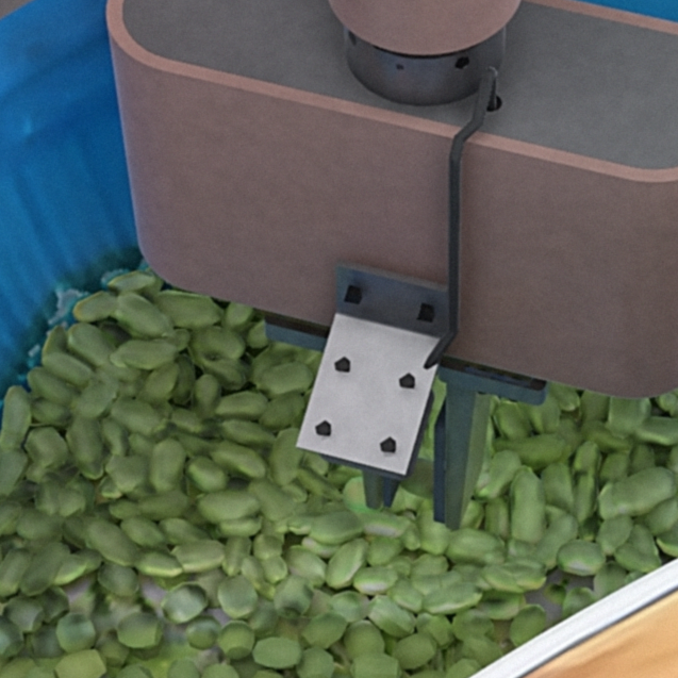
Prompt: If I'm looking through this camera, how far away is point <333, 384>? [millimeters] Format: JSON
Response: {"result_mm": 782}

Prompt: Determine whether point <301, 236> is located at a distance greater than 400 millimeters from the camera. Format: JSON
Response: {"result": true}

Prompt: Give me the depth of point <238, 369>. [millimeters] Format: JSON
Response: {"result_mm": 985}

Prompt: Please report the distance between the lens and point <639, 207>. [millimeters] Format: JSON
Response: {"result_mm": 726}

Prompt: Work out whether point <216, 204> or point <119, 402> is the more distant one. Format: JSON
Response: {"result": "point <119, 402>"}

